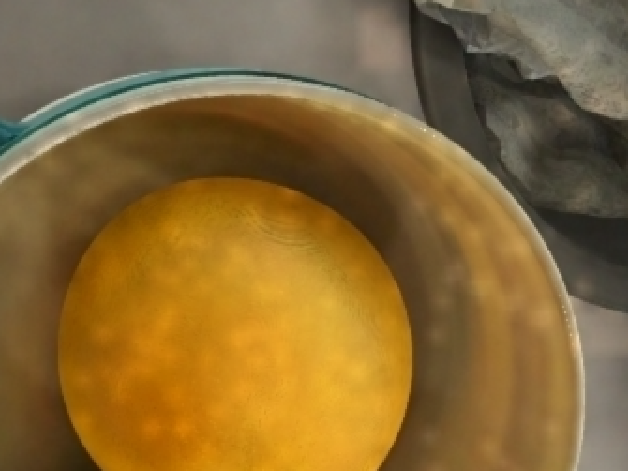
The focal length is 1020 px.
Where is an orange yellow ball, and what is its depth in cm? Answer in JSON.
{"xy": [278, 364], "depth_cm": 15.9}
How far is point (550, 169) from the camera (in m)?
0.265
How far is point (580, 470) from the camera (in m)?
0.280
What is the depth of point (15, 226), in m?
0.207
